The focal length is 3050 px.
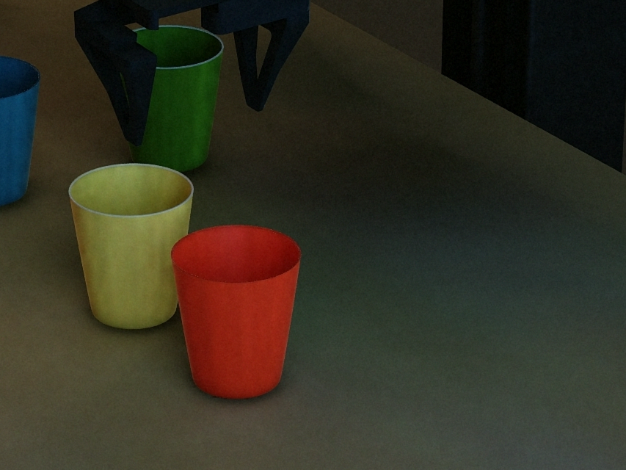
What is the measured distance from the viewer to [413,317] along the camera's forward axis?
1.93 meters

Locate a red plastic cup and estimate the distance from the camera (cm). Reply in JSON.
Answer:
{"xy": [255, 315], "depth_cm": 179.9}

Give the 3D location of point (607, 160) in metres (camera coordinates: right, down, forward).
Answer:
(0.230, -0.058, 2.378)

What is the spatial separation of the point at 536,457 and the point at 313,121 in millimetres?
499

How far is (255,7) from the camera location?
1892mm

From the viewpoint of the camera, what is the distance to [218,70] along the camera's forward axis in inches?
82.85

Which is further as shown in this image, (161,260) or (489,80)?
(489,80)

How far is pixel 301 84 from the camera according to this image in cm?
226.8

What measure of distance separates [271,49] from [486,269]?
208mm

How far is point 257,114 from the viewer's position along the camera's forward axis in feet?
7.28

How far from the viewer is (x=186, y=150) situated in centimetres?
211.4

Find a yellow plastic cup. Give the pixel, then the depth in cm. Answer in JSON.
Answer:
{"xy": [125, 250], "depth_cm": 187.8}

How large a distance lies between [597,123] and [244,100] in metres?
0.29

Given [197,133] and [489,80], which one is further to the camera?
[489,80]

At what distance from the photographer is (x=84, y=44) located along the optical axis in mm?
1891

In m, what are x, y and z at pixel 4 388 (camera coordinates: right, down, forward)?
(-0.187, 0.093, 1.844)

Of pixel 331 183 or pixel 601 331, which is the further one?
pixel 331 183

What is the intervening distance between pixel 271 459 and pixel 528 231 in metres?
0.35

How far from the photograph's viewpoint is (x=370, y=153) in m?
2.16
